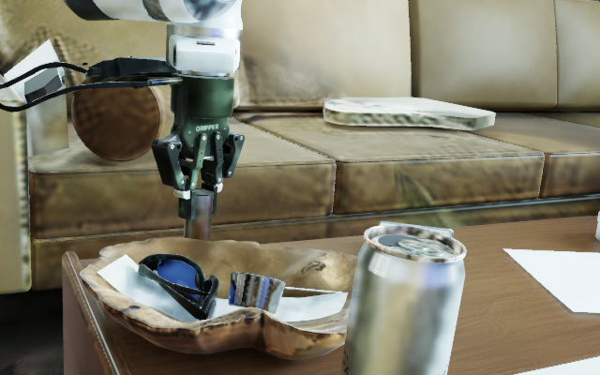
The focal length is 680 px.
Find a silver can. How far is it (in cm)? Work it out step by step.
Position in the image: (429, 276)
Edges: (351, 297), (458, 312)
Apparent size = sqrt((458 - 351)^2 + (312 - 297)^2) = 108 px
Real size ≈ 5.5 cm
Depth = focal length * real size / apparent size = 680 * 5.5 / 108 = 34.6 cm
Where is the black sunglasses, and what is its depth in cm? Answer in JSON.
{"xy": [171, 277], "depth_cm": 71.1}
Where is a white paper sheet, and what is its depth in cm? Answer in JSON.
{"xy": [581, 281], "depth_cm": 86.2}
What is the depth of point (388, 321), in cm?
34.0
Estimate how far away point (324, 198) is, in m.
1.45
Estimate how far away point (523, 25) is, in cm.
231.5
